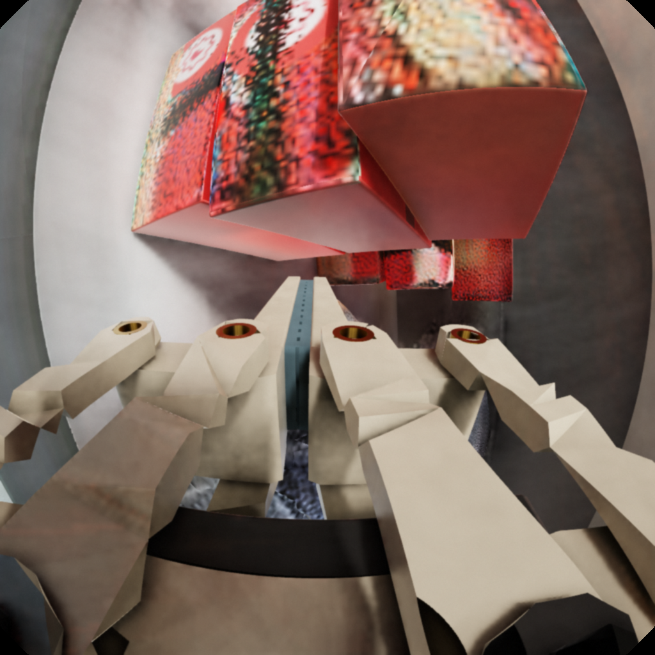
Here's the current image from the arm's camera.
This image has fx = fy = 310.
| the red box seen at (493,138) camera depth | 0.058 meters |
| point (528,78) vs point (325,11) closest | point (528,78) |
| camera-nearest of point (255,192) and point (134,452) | point (134,452) |
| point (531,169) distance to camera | 0.068 meters |
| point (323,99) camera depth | 0.071 meters |
